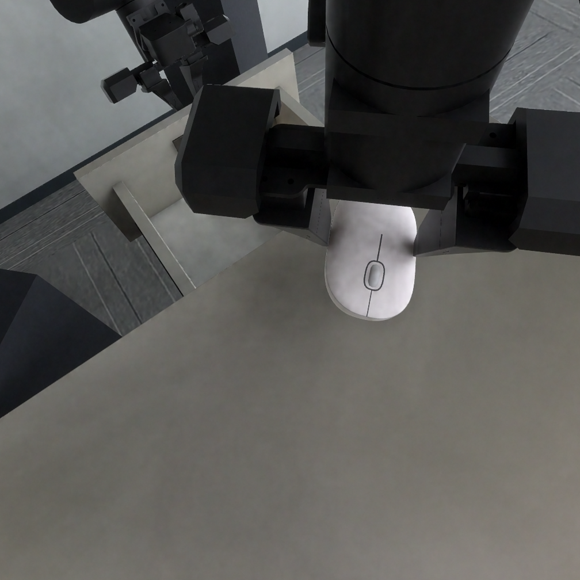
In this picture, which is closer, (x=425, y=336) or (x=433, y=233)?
(x=433, y=233)

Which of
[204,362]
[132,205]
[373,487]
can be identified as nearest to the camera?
[373,487]

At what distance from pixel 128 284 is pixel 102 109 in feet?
1.863

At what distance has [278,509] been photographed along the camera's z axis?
0.846 feet

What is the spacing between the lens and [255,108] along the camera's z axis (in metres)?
0.194

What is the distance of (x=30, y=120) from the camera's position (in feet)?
4.094

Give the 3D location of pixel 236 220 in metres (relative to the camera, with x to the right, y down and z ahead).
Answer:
(-0.079, -0.103, 0.643)

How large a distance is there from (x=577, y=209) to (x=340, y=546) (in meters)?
0.210

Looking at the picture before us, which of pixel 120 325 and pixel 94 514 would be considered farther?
pixel 120 325

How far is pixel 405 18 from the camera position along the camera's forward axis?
0.104m

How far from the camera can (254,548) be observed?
0.250 metres

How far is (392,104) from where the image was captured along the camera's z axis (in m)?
0.129

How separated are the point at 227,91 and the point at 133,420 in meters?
0.218

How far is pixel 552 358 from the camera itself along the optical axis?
0.903ft

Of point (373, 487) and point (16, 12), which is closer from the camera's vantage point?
point (373, 487)

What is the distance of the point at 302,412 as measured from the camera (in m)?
0.281

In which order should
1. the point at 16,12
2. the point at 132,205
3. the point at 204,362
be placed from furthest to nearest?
the point at 16,12 > the point at 132,205 > the point at 204,362

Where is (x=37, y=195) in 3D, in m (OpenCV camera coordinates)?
(-0.828, -0.309, 1.421)

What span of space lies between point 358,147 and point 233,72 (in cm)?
65.5

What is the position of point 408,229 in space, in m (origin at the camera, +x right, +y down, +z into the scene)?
(0.074, -0.038, 0.273)

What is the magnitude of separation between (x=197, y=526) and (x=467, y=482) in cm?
16.2

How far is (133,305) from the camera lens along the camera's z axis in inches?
47.61

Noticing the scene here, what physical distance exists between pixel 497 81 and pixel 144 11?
1264 millimetres
